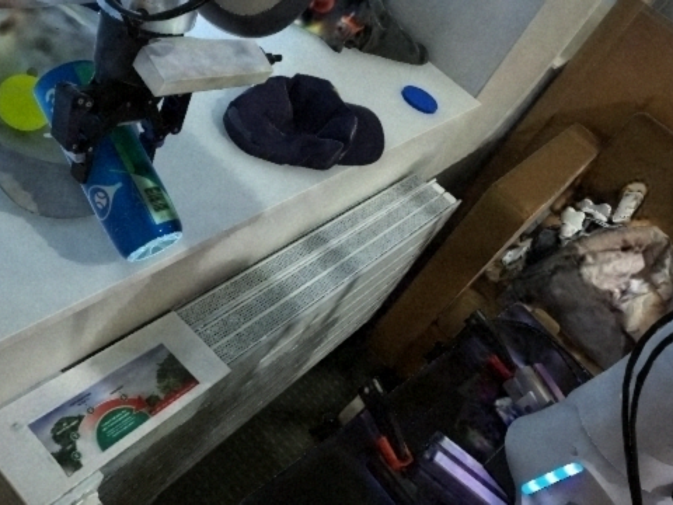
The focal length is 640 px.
(1) The blue can at (119, 209) vs the blue lid at (410, 91), which is nearer the lens?
(1) the blue can
(2) the blue lid
Solution: (1) the blue can
(2) What depth does the camera see the spot at pixel (255, 103) at?
(1) 95.7 cm
(2) 43.6 cm
(3) 210.1 cm
Solution: (1) 95.7 cm
(3) quick check: the navy blue cap at (325, 138) or the spot at pixel (311, 342) closer to cam?
(1) the spot at pixel (311, 342)
(2) the navy blue cap at (325, 138)
Solution: (2) the navy blue cap at (325, 138)
(4) What's the distance from my viewpoint to the spot at pixel (382, 205)?
(1) 68.3 cm
(2) 35.7 cm
(3) 130.8 cm
(4) 18.6 cm
Solution: (3) 130.8 cm
(5) Is the spot at pixel (560, 425) more remote from the camera than the spot at pixel (520, 291)?
(1) Yes
(2) No
Solution: (2) No
(6) Check which of the spot at pixel (44, 70) and the spot at pixel (658, 16) is farther from the camera.
(1) the spot at pixel (44, 70)
(2) the spot at pixel (658, 16)
Solution: (2) the spot at pixel (658, 16)
(7) How far does the blue can at (119, 209) sit from the navy blue cap at (325, 138)?
(1) 61.9 cm
(2) 43.2 cm
(3) 30.1 cm
Solution: (2) 43.2 cm
